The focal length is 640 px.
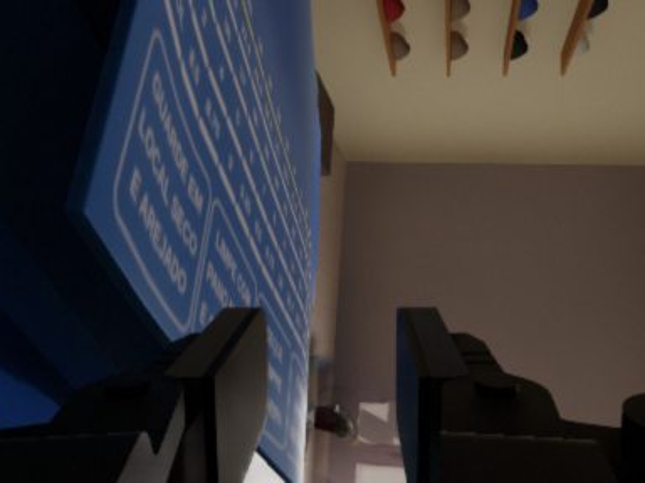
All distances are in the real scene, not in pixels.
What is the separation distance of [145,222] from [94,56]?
62mm

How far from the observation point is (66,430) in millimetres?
64

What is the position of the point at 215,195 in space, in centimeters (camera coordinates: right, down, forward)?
(-3.5, -1.5, 21.5)

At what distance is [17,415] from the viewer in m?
0.21

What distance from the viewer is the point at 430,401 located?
0.259 ft

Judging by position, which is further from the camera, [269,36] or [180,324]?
[269,36]

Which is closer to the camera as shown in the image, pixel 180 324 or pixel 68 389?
pixel 180 324

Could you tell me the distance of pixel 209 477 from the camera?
3.24 inches

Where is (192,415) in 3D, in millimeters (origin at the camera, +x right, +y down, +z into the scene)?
(-16, 21, 79)

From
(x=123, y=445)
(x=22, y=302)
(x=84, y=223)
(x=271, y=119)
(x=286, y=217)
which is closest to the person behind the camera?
(x=123, y=445)

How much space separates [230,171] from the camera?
234 millimetres

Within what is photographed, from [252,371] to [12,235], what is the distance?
80 mm

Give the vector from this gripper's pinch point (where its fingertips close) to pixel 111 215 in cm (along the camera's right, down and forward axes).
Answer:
(-4.2, -2.8, 1.8)

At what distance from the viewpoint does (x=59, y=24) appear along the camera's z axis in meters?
0.17

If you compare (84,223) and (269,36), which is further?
(269,36)

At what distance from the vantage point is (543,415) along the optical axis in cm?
6.5

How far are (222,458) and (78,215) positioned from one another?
5.4cm

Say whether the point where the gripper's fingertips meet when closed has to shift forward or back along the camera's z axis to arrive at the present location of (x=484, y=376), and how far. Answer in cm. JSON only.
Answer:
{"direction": "back", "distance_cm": 3.9}

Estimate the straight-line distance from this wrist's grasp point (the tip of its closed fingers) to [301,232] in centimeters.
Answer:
27.5

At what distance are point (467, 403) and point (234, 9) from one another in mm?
214

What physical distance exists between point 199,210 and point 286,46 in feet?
0.65

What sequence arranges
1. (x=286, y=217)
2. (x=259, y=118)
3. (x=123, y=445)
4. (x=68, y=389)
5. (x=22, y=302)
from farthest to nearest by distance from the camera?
(x=286, y=217) → (x=259, y=118) → (x=68, y=389) → (x=22, y=302) → (x=123, y=445)

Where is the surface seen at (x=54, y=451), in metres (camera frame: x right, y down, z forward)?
(-0.020, 0.016, 0.049)

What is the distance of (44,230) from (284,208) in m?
0.18

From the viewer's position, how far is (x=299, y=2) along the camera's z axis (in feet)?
1.29

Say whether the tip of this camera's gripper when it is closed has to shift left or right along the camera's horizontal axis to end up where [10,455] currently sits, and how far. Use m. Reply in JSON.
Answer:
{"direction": "left", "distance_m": 0.024}

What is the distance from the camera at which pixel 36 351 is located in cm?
22.3
